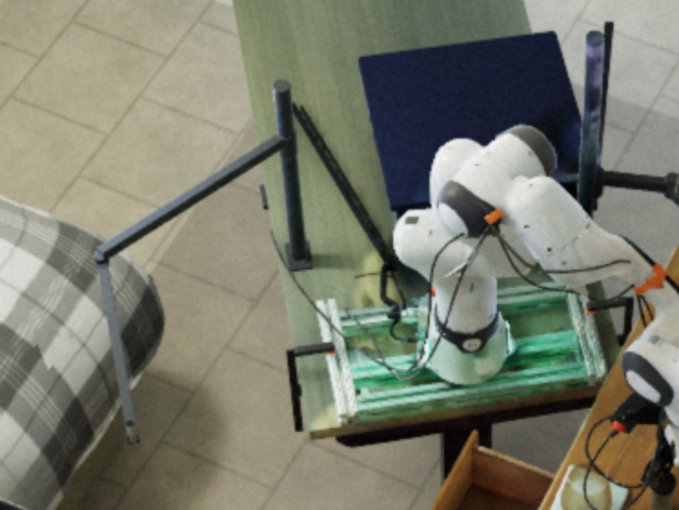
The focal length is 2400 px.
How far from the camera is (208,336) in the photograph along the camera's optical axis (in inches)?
219.15

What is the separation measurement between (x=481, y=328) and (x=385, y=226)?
1.567 ft

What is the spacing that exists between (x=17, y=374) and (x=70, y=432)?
18.2 centimetres

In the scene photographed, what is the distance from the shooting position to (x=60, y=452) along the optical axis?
4.763 meters

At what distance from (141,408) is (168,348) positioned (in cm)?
17.6

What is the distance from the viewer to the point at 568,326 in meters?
4.580

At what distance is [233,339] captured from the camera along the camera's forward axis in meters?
5.557

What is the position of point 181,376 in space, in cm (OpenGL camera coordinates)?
(-36.3, -27.7, -549.8)

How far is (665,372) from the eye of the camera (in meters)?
3.853

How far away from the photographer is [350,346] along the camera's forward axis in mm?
4576

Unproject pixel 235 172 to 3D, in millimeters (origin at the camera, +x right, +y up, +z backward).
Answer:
(-189, 151, -4380)

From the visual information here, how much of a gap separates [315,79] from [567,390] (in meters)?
0.938

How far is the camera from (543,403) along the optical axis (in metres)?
4.508

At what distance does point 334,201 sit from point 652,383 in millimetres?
1117

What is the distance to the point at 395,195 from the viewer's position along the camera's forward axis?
456.5 centimetres

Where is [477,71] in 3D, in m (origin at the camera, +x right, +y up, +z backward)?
(0.274, 0.362, -4.752)

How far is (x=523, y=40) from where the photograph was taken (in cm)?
479.7
